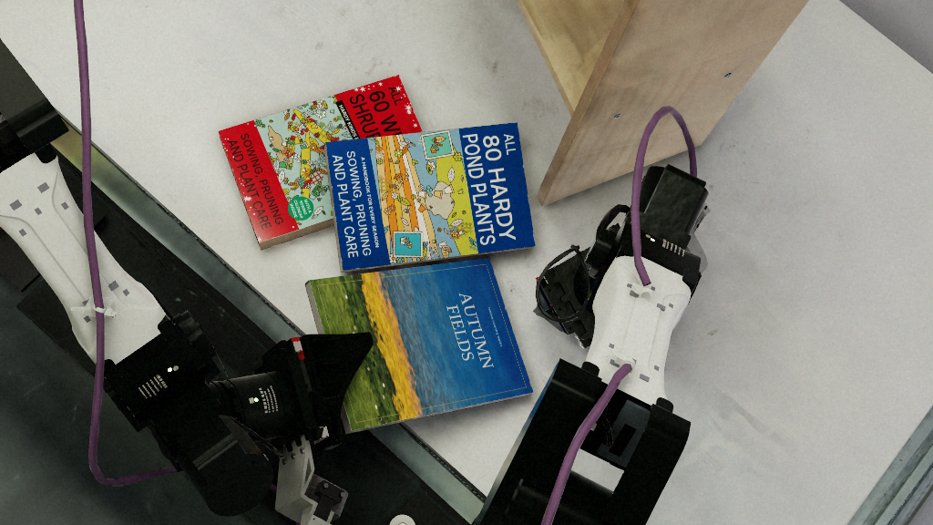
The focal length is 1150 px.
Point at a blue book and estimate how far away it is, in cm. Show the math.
Position in the image: (469, 203)
Edge pixels: (331, 207), (526, 183)
Size in pixels = √((526 − 331)² + (207 − 183)²) = 196 px
Actual size ≈ 20.1 cm
Depth = focal length × actual size / size in pixels = 1150 × 20.1 / 196 = 117.9 cm
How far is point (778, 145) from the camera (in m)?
1.269
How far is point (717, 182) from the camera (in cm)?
124.7
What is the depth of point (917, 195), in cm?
126.8
